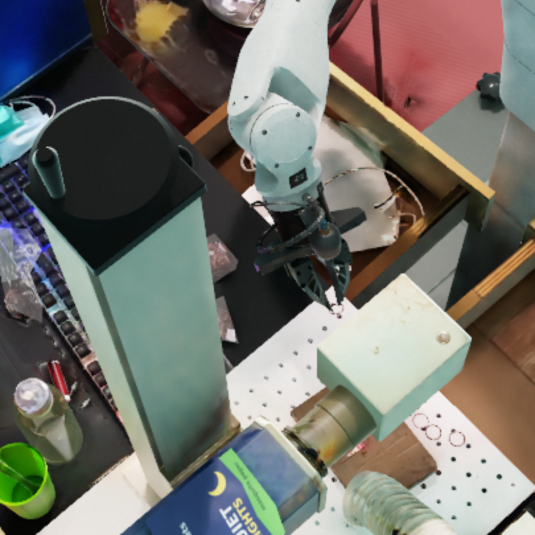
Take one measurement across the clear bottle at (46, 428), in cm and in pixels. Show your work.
True size ≈ 6.3 cm
Edge pixels: (27, 441), (72, 413)
Apparent size = √((72 − 27)² + (441 − 413)²) = 53 px
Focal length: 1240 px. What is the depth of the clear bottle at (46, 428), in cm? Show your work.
Depth = focal length × true size / apparent size = 1240 × 6.3 / 53 = 147.4 cm
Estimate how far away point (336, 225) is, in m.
1.51
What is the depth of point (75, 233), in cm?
82.0
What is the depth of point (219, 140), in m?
1.92
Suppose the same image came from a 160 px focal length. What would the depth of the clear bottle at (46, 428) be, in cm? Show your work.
Depth = focal length × true size / apparent size = 160 × 6.3 / 53 = 19.0 cm
